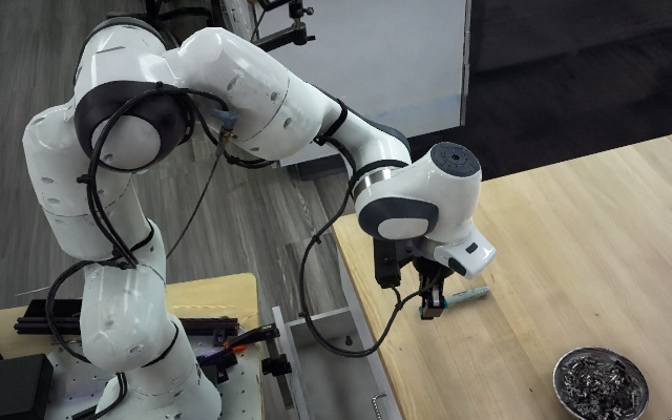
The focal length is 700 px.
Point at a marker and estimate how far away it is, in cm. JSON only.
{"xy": [460, 299], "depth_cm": 126.3}
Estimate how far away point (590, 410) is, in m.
1.07
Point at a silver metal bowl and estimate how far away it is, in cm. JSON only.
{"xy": [637, 376], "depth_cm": 110.1}
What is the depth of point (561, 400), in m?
1.07
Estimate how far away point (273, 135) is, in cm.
80.7
